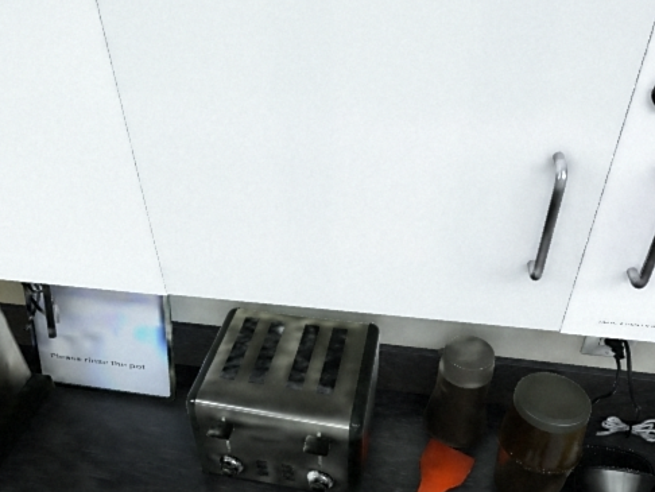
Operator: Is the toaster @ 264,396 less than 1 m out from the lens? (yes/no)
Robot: yes
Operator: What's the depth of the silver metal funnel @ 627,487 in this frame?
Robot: 0.840 m
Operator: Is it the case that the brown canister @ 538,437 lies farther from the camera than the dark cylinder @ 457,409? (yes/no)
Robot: no
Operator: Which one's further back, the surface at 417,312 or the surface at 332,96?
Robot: the surface at 417,312
